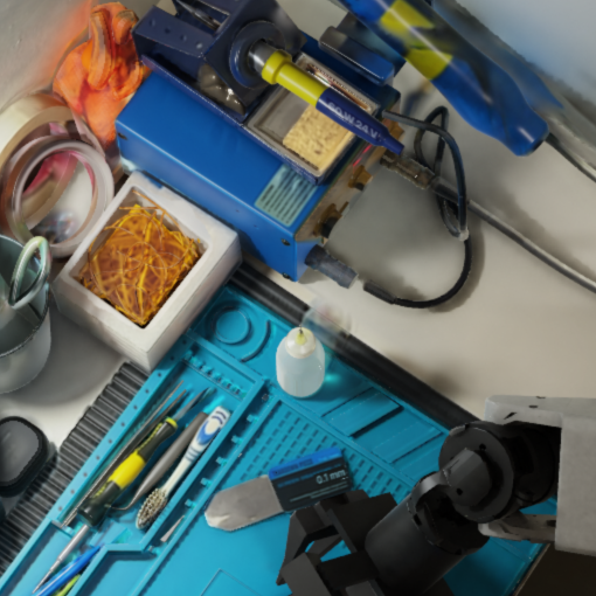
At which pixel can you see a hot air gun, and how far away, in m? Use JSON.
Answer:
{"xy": [456, 78], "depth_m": 1.874}

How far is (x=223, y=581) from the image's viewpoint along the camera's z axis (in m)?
1.855

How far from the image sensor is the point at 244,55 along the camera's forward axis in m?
1.814

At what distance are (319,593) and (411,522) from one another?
83 mm

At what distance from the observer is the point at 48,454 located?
6.161ft

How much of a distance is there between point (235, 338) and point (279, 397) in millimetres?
59

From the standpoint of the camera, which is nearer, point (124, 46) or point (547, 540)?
point (547, 540)

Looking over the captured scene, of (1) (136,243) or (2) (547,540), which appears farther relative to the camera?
(1) (136,243)

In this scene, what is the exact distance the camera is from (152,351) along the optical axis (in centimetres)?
187.3

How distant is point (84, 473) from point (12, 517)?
63 mm

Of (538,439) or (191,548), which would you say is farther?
(191,548)

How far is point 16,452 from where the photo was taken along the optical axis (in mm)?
1867

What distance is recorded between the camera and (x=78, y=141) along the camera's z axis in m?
1.899

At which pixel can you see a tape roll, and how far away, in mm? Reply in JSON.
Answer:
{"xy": [92, 153], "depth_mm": 1909}

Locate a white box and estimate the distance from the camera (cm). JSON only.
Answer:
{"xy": [168, 326], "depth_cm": 187.3}

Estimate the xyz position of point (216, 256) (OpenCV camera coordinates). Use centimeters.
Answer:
(-6.1, -3.1, 188.8)

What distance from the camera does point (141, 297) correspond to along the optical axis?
6.193 ft

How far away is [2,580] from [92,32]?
40.8cm

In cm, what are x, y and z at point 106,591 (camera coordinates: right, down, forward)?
(-14.0, 21.5, 185.3)

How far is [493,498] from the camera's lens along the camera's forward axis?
1656mm
